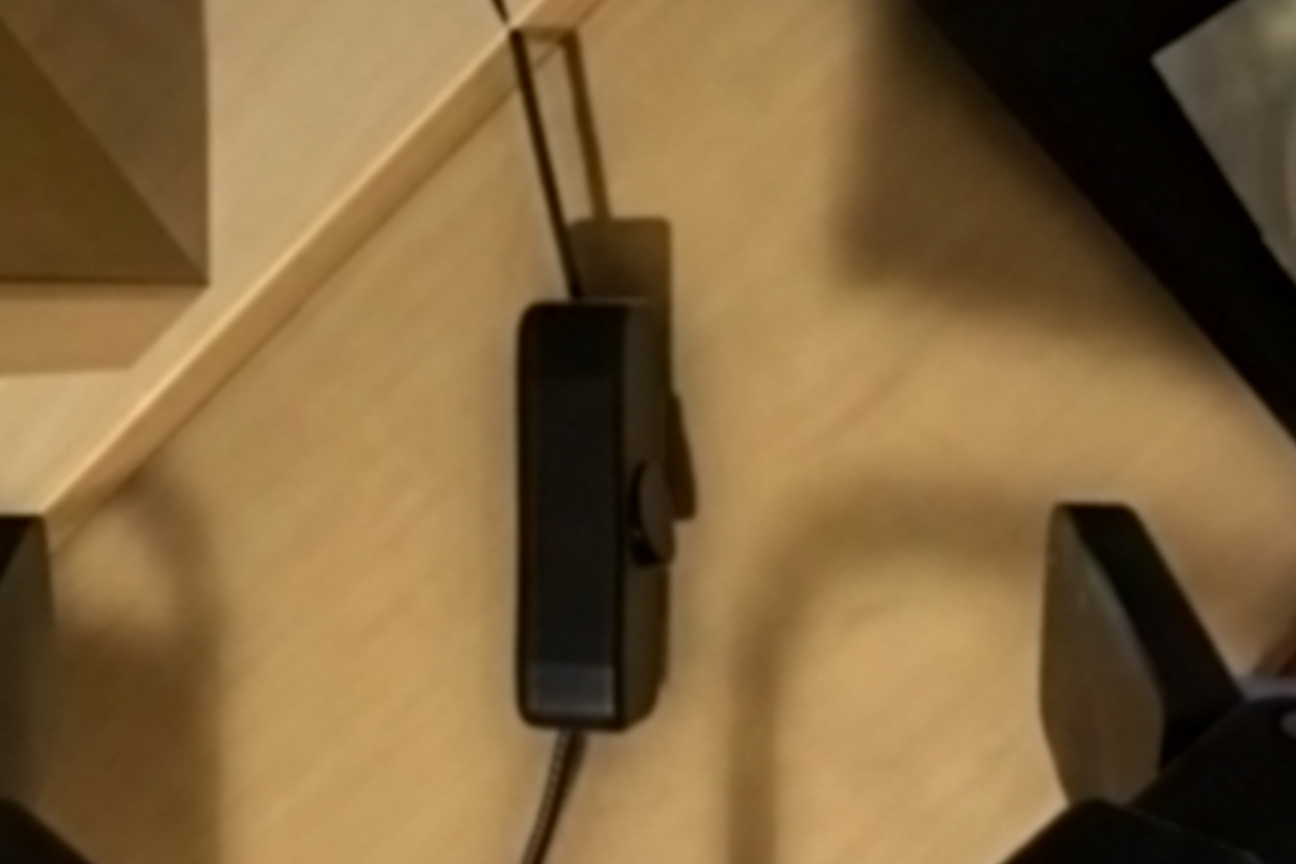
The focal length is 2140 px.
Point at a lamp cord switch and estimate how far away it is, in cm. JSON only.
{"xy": [602, 599], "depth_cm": 28.4}
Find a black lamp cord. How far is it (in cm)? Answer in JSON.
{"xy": [563, 774], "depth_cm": 29.8}
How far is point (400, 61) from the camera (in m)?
0.294
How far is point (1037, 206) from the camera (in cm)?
28.2
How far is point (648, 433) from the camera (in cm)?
29.3
